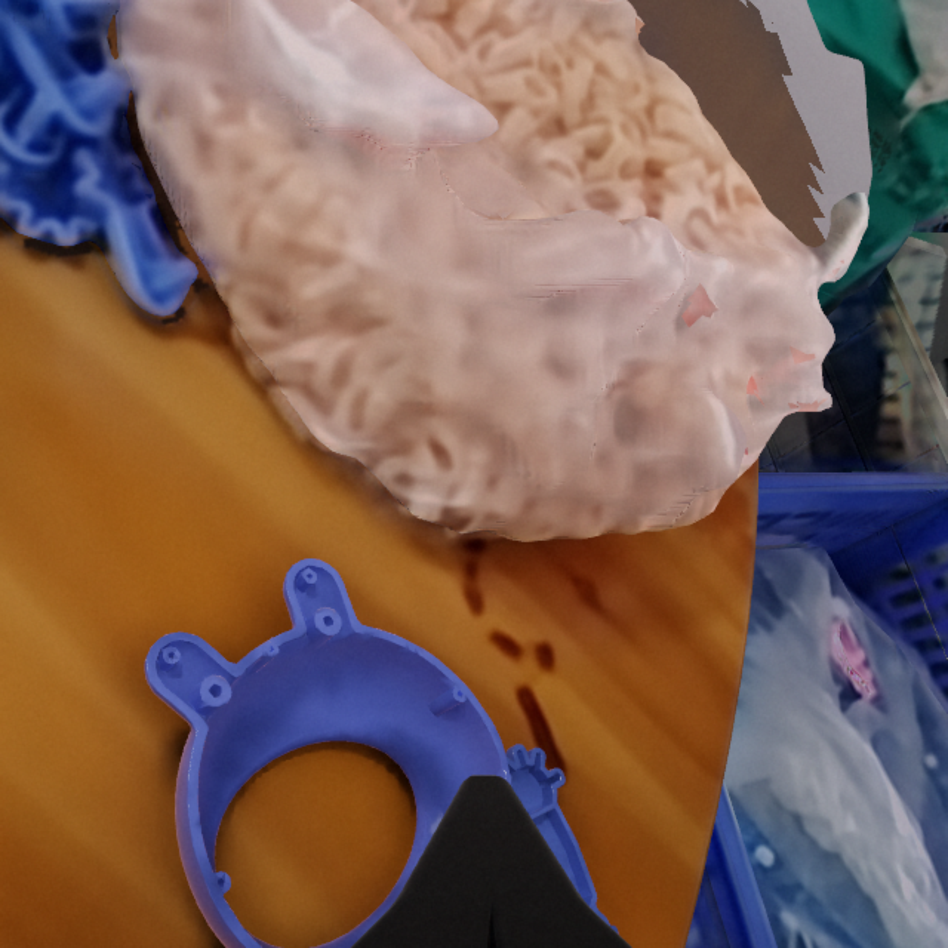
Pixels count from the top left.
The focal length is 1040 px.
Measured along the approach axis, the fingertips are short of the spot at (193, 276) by 0.123 meters.
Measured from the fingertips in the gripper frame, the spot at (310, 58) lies 0.031 meters left, 0.080 meters up and 0.108 meters forward.
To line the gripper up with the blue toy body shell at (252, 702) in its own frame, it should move 0.041 meters left and 0.028 meters down.
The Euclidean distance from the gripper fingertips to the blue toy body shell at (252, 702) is 0.080 meters.
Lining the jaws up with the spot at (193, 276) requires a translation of 0.060 meters left and 0.037 meters up.
